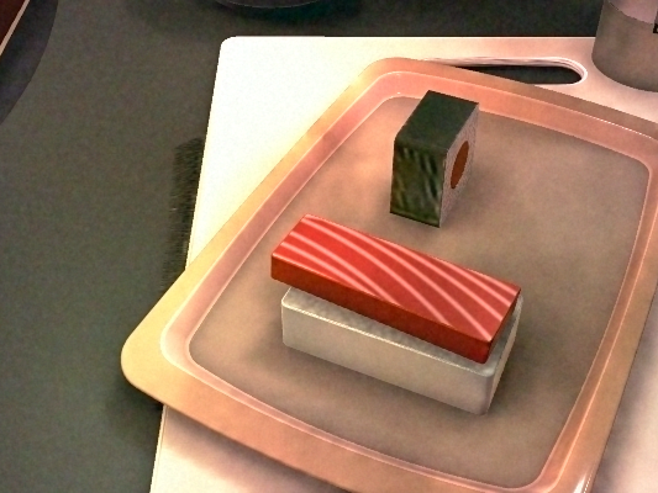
Input: Range to the white sushi block at (330, 332)?
[A] 28 cm
[B] 77 cm
[C] 46 cm
[D] 17 cm
Output: A
Input: If I'm looking through this camera, how far away is the point at (501, 366)?
[A] 27 cm
[B] 60 cm
[C] 13 cm
Output: A
Input: Can you tell if the red salmon topping at (319, 269) is more than 17 cm away from the camera?
[A] Yes
[B] No
Output: A
Input: Could you estimate how far the point at (382, 79) is from the camera?
[A] 40 cm
[B] 22 cm
Output: A
